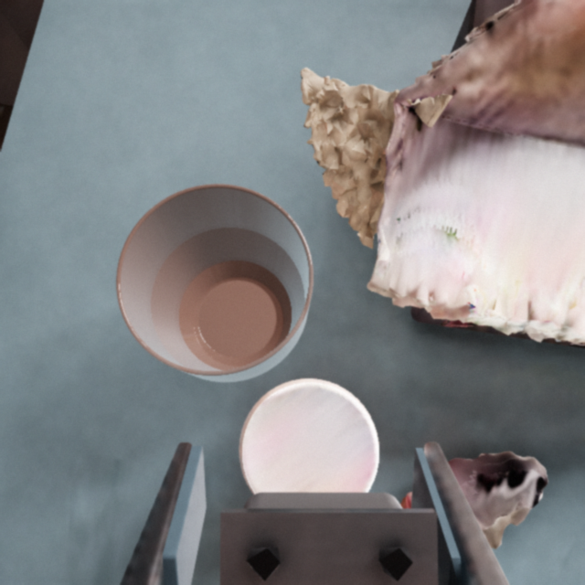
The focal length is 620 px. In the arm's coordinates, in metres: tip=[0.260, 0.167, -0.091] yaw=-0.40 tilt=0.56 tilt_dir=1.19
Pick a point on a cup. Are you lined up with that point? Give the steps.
Cup: pixel (231, 270)
Where the gripper would land: (308, 475)
Error right in the image ≈ -0.033 m
Error up in the image ≈ 0.085 m
Image right, in the arm's axes = (cos(yaw), sin(yaw)) = (cos(-0.40), sin(-0.40)) = (0.921, -0.389)
Image up, in the arm's axes = (-sin(yaw), cos(yaw)) = (0.389, 0.921)
Move = error right × image right + error up × image up = -0.033 × (0.921, -0.389) + 0.085 × (0.389, 0.921) = (0.003, 0.091) m
Goal = tip + move = (0.260, 0.167) + (0.003, 0.091) = (0.263, 0.258) m
Distance to move = √(0.003² + 0.091²) = 0.091 m
Lined up (within 0.02 m)? 0.091 ≥ 0.02, so no
